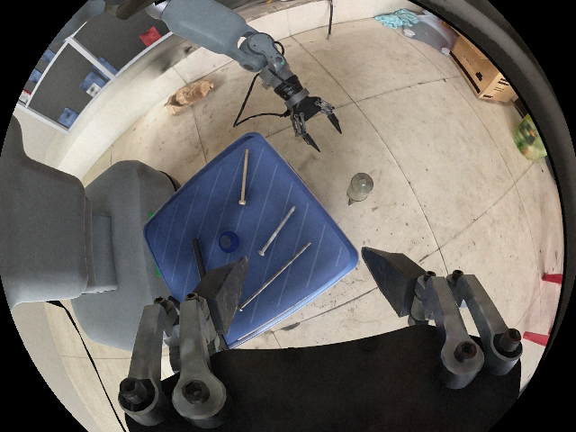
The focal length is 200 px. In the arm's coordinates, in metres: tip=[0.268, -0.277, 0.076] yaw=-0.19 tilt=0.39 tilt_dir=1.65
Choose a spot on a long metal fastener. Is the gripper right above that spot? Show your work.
Long metal fastener: pixel (309, 243)
Going straight down, the gripper lands at: (309, 251)
Error right in the image ≈ 0.000 m
Error up in the image ≈ 0.009 m
Image right, in the arm's axes = (cos(yaw), sin(yaw)) = (cos(-0.19), sin(-0.19)) = (0.982, -0.189)
Image up, in the arm's axes = (-sin(yaw), cos(yaw)) = (0.189, 0.982)
Move = error right * image right + error up * image up = 0.000 * (0.982, -0.189) + 0.009 * (0.189, 0.982) = (0.002, 0.009) m
Target = tip + move = (0.268, -0.277) + (0.002, 0.009) = (0.270, -0.268) m
Distance to move = sqrt(0.002^2 + 0.009^2) = 0.009 m
Lined up (within 0.02 m)? 0.009 < 0.02, so yes
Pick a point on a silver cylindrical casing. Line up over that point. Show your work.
Silver cylindrical casing: pixel (361, 191)
Going straight down, the gripper lands at: (309, 251)
Error right in the image ≈ 0.128 m
Error up in the image ≈ 0.128 m
Image right, in the arm's axes = (cos(yaw), sin(yaw)) = (cos(-0.19), sin(-0.19)) = (0.982, -0.189)
Image up, in the arm's axes = (-sin(yaw), cos(yaw)) = (0.189, 0.982)
Move = error right * image right + error up * image up = 0.128 * (0.982, -0.189) + 0.128 * (0.189, 0.982) = (0.150, 0.102) m
Target = tip + move = (0.268, -0.277) + (0.150, 0.102) = (0.418, -0.175) m
Distance to move = sqrt(0.150^2 + 0.102^2) = 0.181 m
Lined up already (within 0.02 m)? 0.181 >= 0.02, so no
